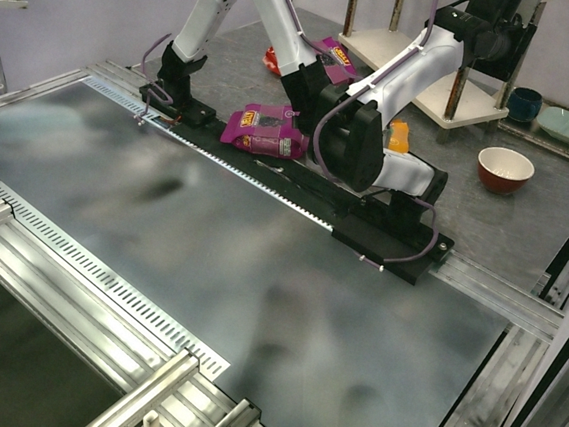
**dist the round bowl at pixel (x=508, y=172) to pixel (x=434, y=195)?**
0.36 meters

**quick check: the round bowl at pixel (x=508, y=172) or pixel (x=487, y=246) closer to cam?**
pixel (x=487, y=246)

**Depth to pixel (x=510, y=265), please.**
1.07 meters

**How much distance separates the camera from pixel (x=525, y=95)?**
1.51 meters

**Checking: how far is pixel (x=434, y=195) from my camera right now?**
1.01 meters

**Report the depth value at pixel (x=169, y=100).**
1.19 meters

